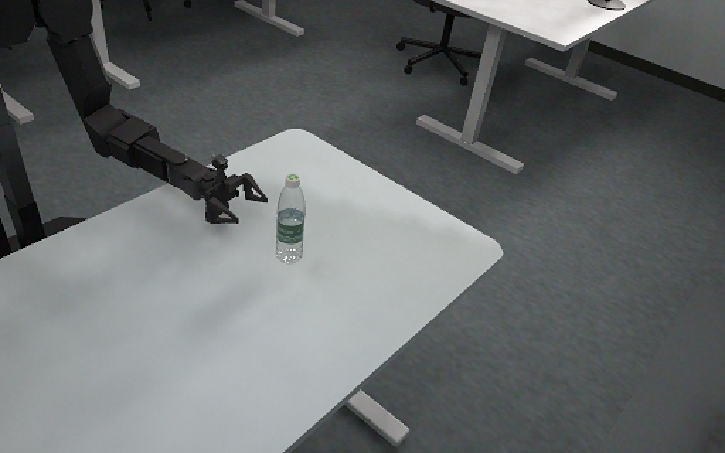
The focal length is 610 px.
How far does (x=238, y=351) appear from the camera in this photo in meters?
1.19

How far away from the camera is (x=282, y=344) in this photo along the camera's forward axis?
121.5cm

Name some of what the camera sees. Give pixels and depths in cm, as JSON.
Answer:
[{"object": "clear water bottle", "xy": [290, 198], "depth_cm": 128.1}]

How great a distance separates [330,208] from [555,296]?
128.0 cm

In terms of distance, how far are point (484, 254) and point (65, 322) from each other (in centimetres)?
95.1

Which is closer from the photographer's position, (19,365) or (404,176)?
(19,365)

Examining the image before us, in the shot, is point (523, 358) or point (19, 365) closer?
point (19, 365)

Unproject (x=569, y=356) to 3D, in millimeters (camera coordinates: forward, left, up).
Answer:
(2219, -761, -475)

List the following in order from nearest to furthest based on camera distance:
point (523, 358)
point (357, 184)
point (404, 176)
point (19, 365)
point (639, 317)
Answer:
1. point (19, 365)
2. point (357, 184)
3. point (523, 358)
4. point (639, 317)
5. point (404, 176)

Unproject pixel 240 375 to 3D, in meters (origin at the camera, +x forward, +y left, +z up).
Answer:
(1.146, 0.232, -0.283)

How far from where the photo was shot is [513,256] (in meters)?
2.62

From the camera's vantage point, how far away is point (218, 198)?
145.3cm

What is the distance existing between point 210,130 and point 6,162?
5.347ft

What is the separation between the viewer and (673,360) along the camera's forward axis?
226.2 cm

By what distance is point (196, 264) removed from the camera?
136.2 centimetres

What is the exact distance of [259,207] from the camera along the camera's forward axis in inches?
60.80

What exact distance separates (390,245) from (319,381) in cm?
44.1

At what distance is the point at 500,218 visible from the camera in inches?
111.01
